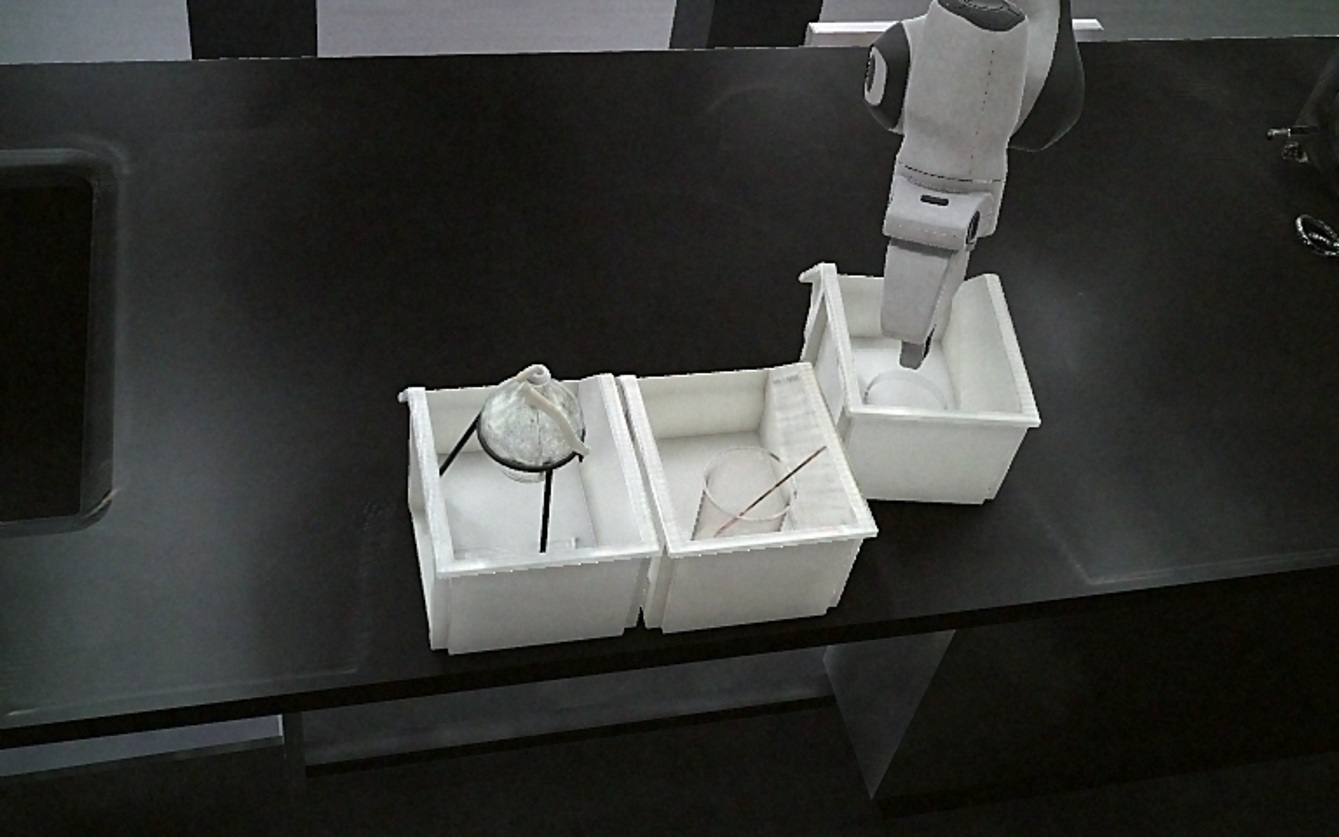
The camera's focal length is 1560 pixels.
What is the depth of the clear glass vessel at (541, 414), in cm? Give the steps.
True size ≈ 7.3 cm
Edges: (481, 429), (580, 405)
Size in the image = sqrt((580 - 481)^2 + (429 - 405)^2) = 102 px
Distance from the camera = focal length * true size / size in the image = 1560 * 7.3 / 102 = 111.6 cm
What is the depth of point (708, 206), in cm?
155.2
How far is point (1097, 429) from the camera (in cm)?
141.8
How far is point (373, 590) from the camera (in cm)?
119.0
